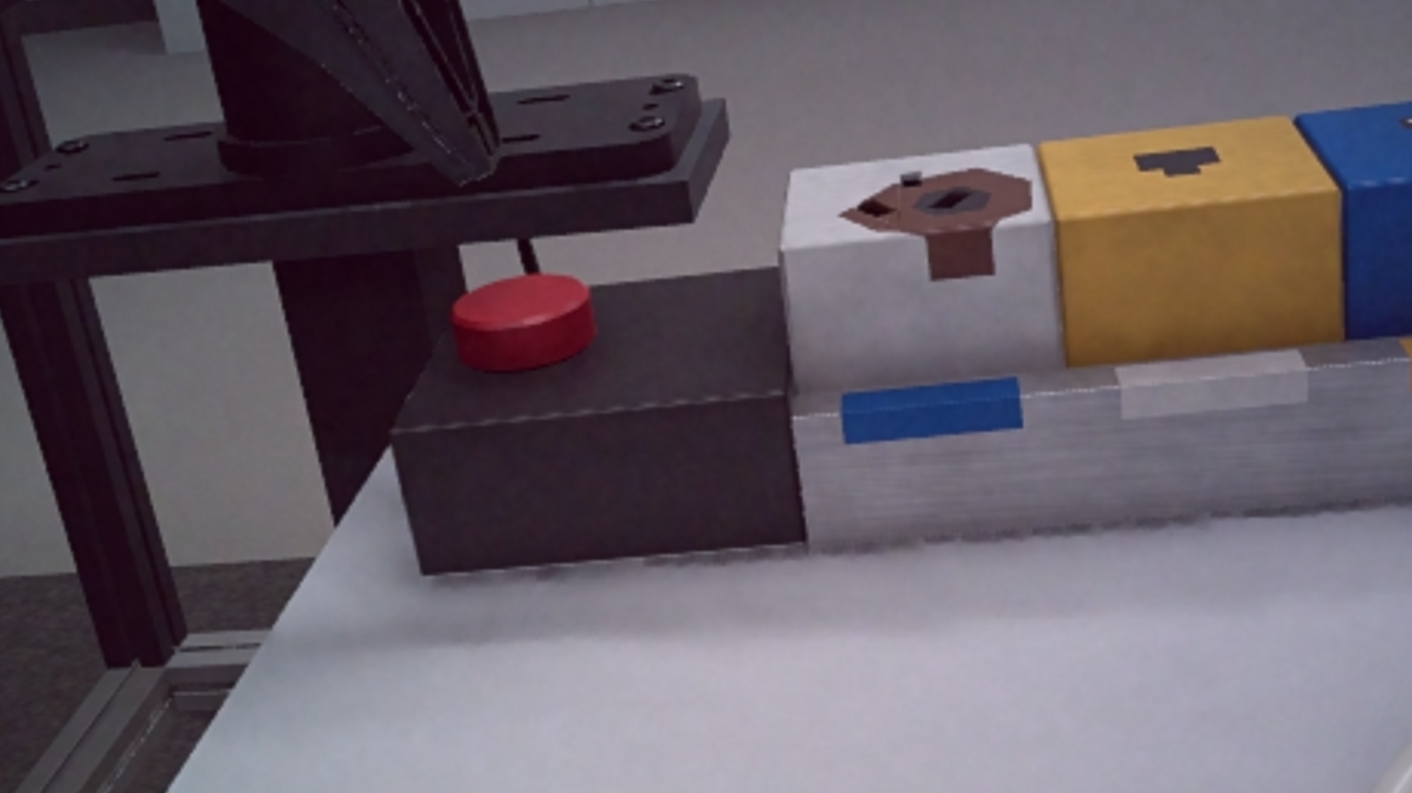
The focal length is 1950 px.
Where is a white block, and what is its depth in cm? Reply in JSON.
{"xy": [889, 240], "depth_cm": 32.5}
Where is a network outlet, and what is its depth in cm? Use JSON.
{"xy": [1147, 274], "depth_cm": 32.3}
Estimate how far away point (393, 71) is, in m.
0.33
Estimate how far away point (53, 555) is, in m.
1.84
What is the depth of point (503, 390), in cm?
34.4
